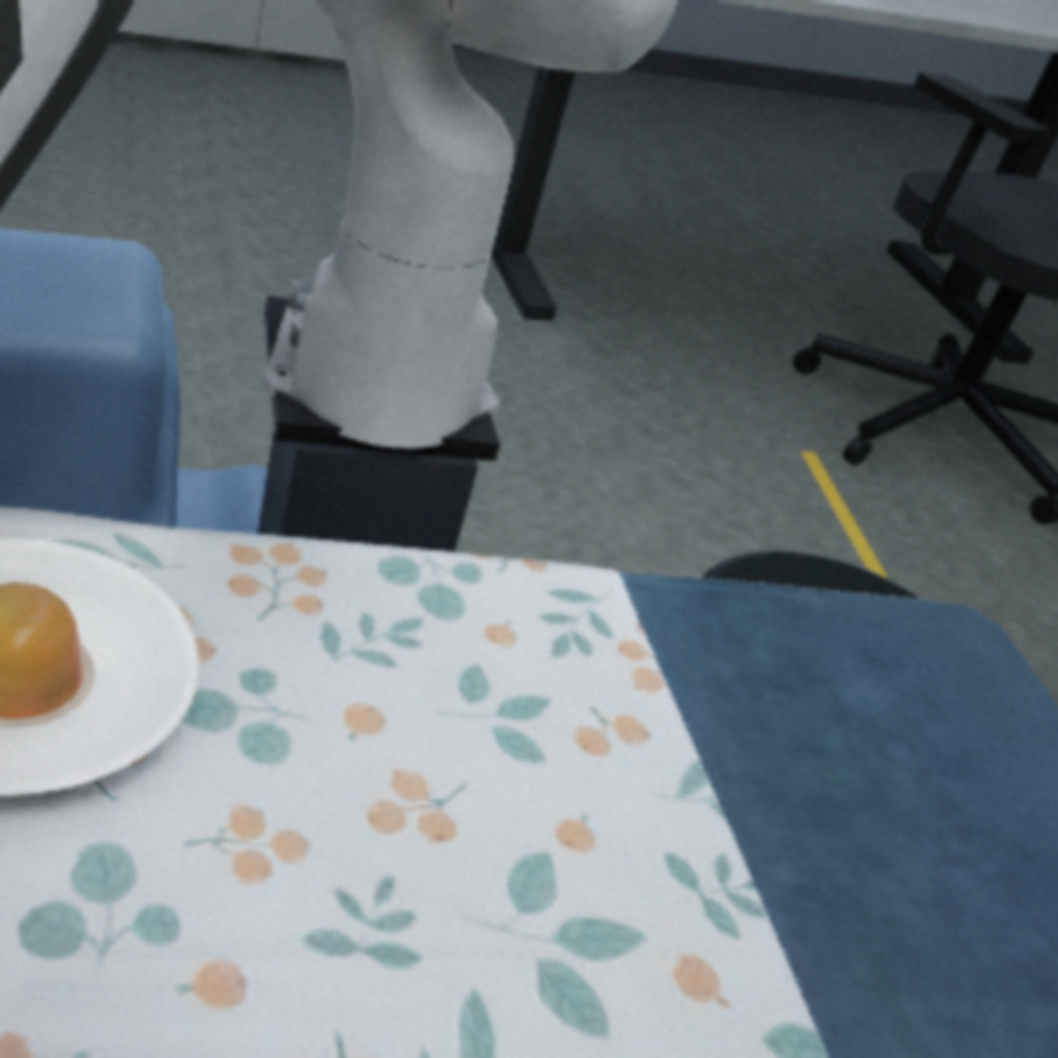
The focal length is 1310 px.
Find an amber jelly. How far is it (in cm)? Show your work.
Location: (22, 638)
Edge pixels: (14, 581), (14, 727)
Size in the image = 727 - 581 = 146 px
Real size: about 7.8 cm
Depth = focal length * real size / size in the image = 1310 * 7.8 / 146 = 70.0 cm
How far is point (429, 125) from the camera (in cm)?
85.7
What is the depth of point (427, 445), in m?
0.98
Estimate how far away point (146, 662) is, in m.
0.75
